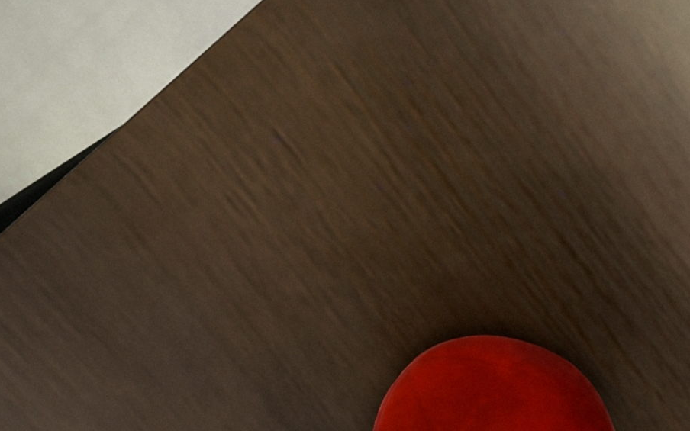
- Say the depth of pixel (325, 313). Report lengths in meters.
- It's about 0.193 m away.
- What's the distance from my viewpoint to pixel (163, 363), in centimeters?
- That's 19.8 cm.
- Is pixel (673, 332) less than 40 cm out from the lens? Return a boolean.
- true
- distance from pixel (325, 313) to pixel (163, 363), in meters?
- approx 0.038 m
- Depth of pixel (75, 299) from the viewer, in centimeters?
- Approximately 19.6 cm.
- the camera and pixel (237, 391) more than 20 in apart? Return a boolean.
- false
